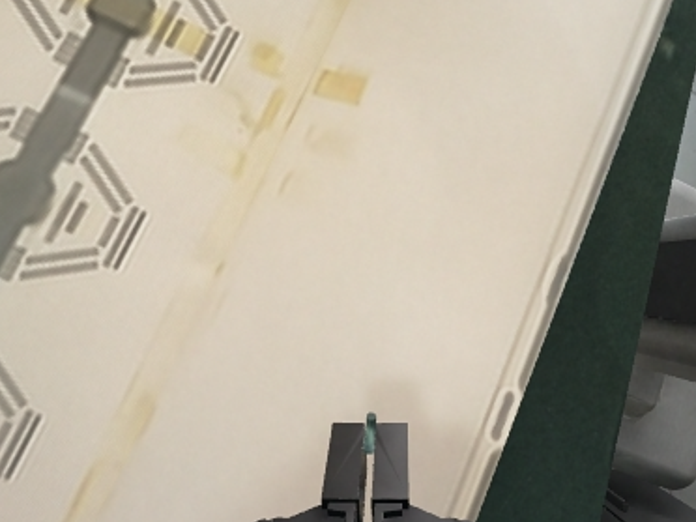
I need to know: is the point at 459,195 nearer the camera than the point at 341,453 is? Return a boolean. false
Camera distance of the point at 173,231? Roughly 0.201 m.
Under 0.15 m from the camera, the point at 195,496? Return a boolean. false
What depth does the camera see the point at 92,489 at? Roughly 0.198 m from the viewpoint.
